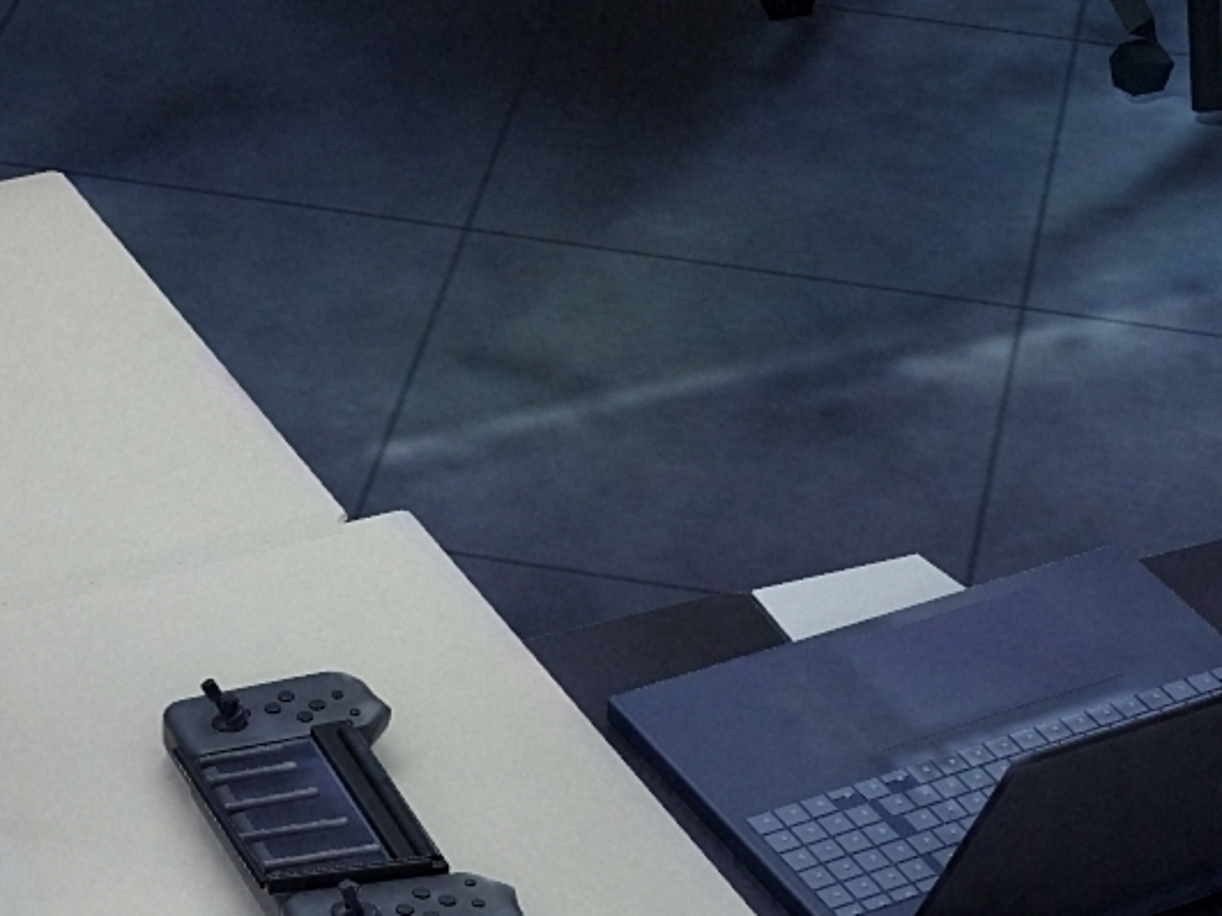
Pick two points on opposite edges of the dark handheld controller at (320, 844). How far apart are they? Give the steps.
True size: about 8.9 cm
Edges: (250, 893), (399, 791)
Size in pixels = sqrt((399 - 250)^2 + (893 - 791)^2) = 181 px
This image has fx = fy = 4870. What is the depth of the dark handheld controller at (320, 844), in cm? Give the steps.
Depth = focal length * true size / size in pixels = 4870 * 8.9 / 181 = 239.5 cm
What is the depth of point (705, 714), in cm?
275.5
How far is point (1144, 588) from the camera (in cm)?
286.8
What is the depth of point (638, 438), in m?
4.125
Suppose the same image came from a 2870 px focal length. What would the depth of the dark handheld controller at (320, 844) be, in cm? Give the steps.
Depth = focal length * true size / size in pixels = 2870 * 8.9 / 181 = 141.1 cm
